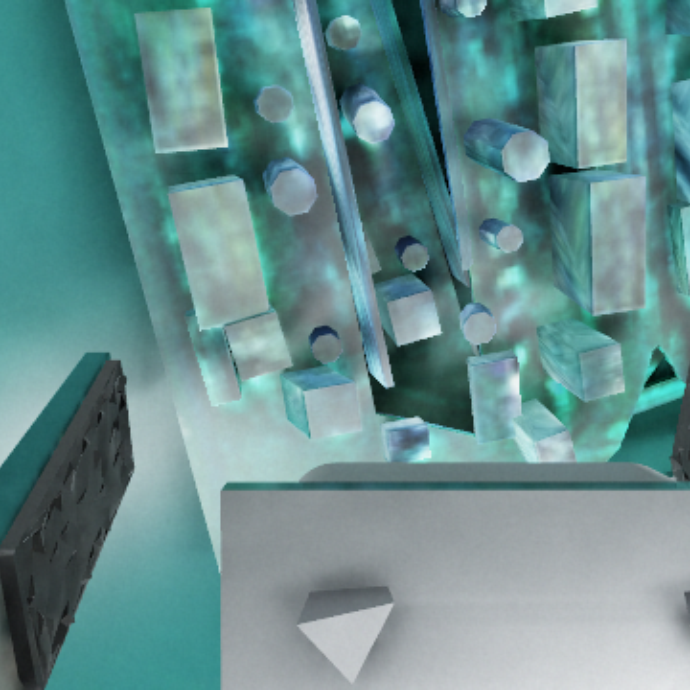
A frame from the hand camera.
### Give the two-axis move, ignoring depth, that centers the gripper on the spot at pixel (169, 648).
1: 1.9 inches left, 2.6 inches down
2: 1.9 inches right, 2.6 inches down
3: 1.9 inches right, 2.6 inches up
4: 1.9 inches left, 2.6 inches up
1

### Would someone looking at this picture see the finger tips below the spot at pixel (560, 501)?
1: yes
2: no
2

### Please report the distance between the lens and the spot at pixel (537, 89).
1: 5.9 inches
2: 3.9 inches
1

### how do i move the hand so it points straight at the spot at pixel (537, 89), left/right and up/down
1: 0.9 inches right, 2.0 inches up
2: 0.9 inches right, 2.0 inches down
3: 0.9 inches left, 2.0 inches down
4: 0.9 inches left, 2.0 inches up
1

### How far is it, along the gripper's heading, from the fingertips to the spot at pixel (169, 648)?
0.5 inches.

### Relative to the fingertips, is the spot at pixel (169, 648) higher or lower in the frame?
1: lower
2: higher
1

